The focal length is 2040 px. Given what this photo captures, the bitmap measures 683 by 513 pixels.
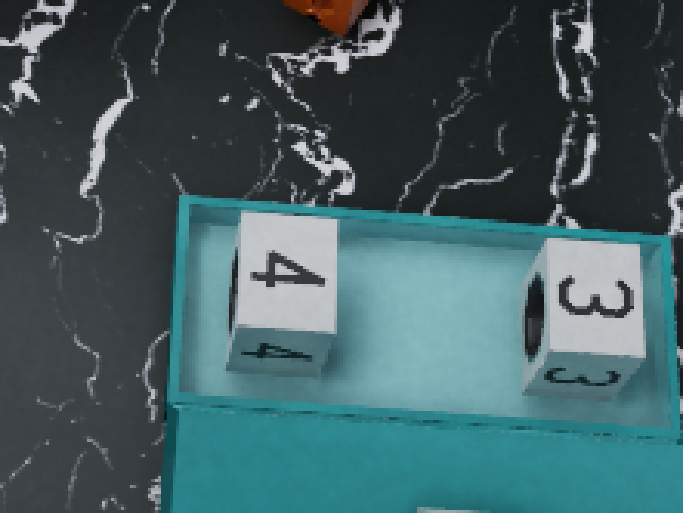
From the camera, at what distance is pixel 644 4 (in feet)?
2.906

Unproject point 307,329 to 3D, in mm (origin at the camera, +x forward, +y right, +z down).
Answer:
(740, -12, 26)

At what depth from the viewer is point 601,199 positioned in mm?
842

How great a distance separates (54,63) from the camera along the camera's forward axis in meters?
0.830

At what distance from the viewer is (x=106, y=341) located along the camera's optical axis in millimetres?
783

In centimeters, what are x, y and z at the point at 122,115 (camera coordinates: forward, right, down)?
(82.5, -8.9, -5.7)

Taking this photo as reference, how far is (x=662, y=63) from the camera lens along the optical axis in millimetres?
874

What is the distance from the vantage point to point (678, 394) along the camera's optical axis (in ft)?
2.574

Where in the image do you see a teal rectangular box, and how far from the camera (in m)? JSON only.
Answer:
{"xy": [428, 449], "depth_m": 0.677}

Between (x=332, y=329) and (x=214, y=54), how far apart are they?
0.158 meters

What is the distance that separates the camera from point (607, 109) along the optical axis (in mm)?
860

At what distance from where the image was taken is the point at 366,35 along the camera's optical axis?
0.858 metres

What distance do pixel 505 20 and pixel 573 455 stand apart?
252 millimetres
